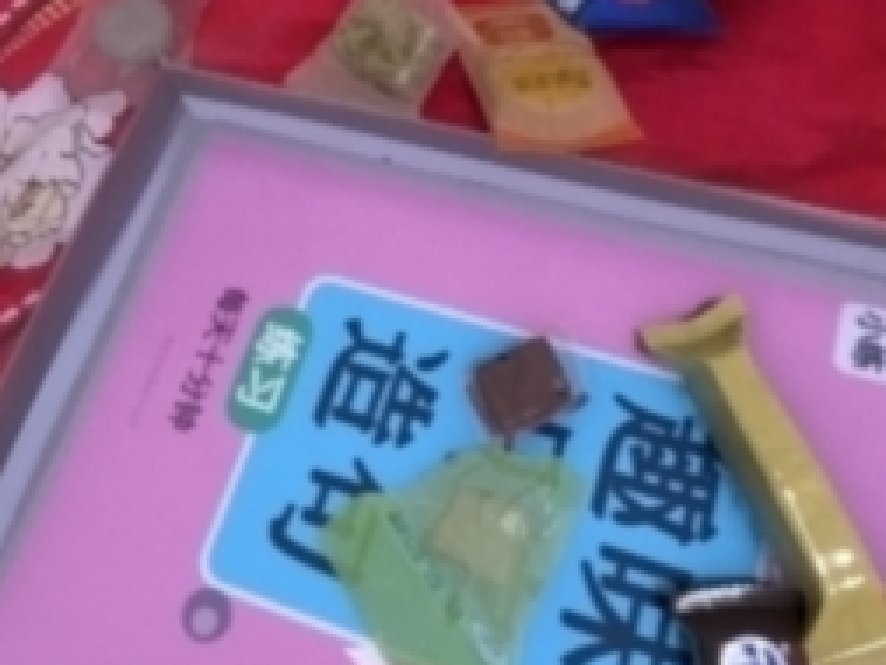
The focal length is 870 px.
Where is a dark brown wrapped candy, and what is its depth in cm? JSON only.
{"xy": [534, 369], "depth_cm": 27.8}
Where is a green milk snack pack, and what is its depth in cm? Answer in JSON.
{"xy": [478, 596], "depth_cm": 26.0}
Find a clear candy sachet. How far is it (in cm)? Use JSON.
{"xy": [96, 57], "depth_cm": 34.5}
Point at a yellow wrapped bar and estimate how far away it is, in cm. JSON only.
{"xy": [800, 530], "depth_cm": 24.5}
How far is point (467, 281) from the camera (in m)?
0.312
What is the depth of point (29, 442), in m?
0.304
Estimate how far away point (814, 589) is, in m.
0.243
